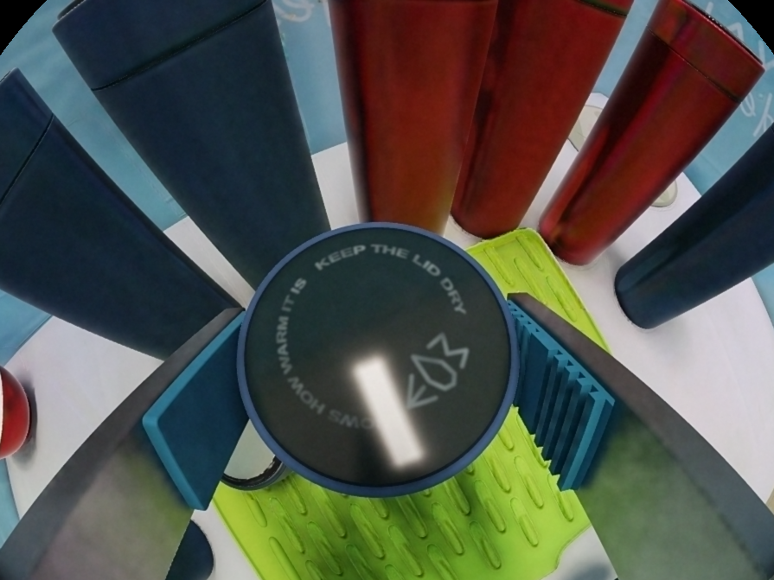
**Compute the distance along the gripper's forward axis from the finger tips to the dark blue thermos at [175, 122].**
8 mm.

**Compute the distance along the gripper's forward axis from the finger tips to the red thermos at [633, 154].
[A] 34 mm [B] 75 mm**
B

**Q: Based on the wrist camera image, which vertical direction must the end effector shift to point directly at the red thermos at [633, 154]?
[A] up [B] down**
A

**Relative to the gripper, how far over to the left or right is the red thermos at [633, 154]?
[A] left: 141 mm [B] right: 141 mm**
B

